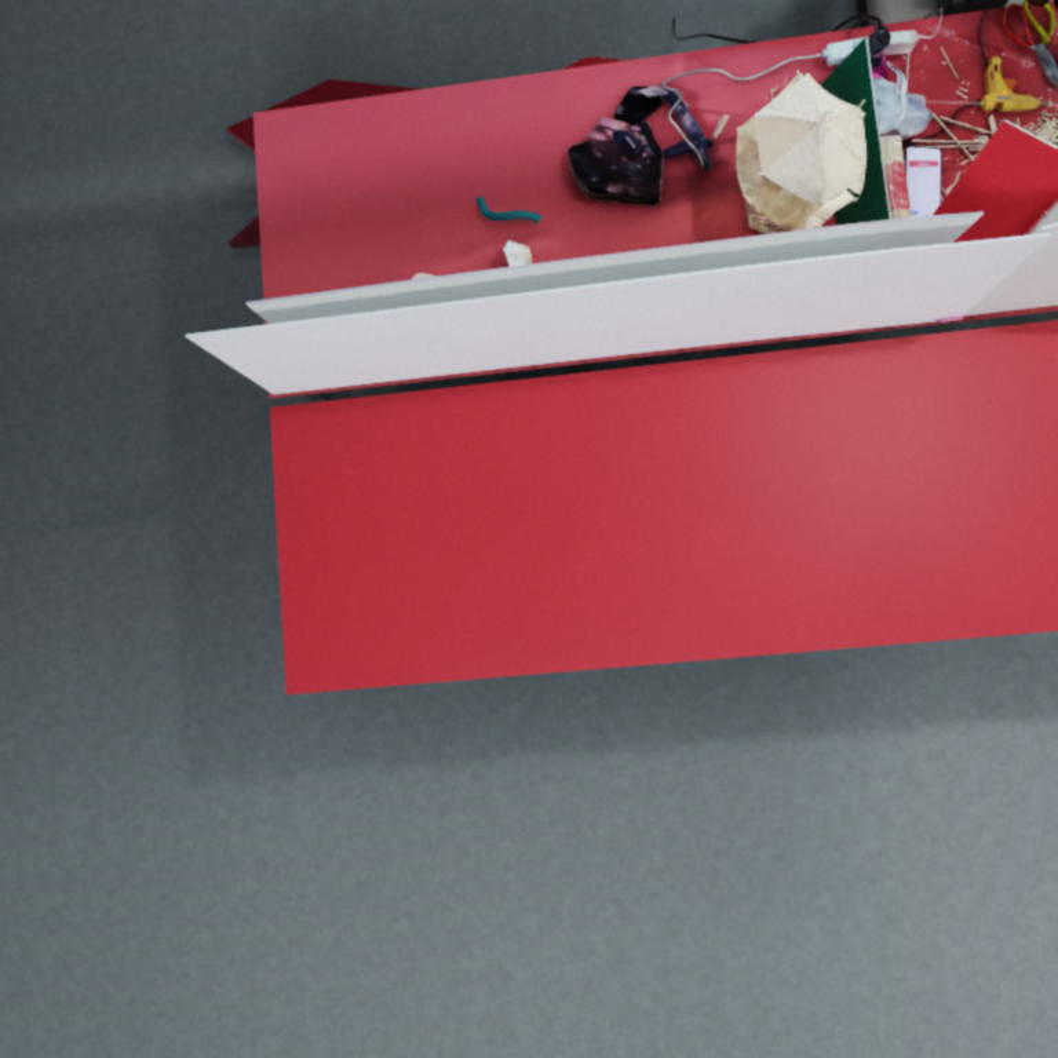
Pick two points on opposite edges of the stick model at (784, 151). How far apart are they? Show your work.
Real size ≈ 24.2 cm
Edge pixels: (735, 153), (866, 149)
Size in pixels = √((866 − 735)² + (153 − 149)²) = 131 px
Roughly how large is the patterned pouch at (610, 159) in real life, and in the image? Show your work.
Real size ≈ 20.2 cm
Edge pixels: (569, 156), (663, 165)
Size in pixels = √((663 − 569)² + (165 − 156)²) = 94 px
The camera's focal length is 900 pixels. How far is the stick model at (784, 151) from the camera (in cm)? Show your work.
Distance = focal length × real size / size in pixels = 900 × 24.2 / 131 = 166.3 cm
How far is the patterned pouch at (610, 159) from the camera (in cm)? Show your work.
Distance = focal length × real size / size in pixels = 900 × 20.2 / 94 = 193.4 cm
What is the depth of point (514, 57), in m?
2.742
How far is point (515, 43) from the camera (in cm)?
274.6
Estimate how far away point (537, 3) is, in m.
2.752
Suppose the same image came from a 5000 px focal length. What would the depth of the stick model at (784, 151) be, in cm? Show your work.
Distance = focal length × real size / size in pixels = 5000 × 24.2 / 131 = 923.7 cm
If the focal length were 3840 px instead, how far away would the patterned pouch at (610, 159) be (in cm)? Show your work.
Distance = focal length × real size / size in pixels = 3840 × 20.2 / 94 = 825.2 cm
